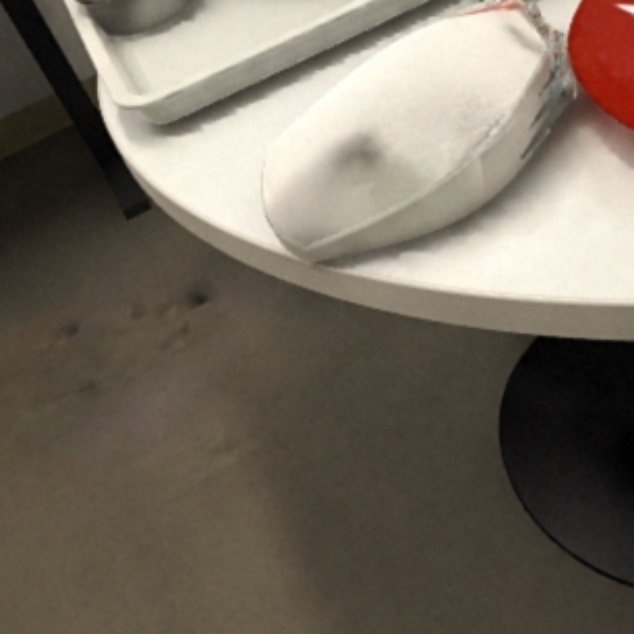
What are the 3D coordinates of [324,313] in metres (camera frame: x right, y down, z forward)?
(0.015, -0.009, 1.430)

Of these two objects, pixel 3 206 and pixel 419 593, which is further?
pixel 3 206

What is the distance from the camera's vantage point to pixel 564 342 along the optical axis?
120.2 centimetres

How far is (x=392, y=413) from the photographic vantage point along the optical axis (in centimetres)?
123.9

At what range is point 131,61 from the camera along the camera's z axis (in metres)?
0.60

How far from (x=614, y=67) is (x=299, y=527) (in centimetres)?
89.8

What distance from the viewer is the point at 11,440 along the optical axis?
1470 mm

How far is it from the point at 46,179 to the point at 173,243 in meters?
0.56

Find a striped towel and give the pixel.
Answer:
[386,125]

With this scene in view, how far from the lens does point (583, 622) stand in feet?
3.13

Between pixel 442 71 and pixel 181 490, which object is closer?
pixel 442 71

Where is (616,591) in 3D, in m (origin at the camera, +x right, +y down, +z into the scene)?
(0.348, 0.315, 0.963)

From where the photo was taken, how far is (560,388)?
1.15m

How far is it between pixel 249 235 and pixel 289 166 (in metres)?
0.05

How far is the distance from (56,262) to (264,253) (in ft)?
4.91

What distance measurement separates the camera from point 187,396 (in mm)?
1403

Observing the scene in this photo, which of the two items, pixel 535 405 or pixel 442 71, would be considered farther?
pixel 535 405

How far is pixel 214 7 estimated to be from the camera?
62.5cm
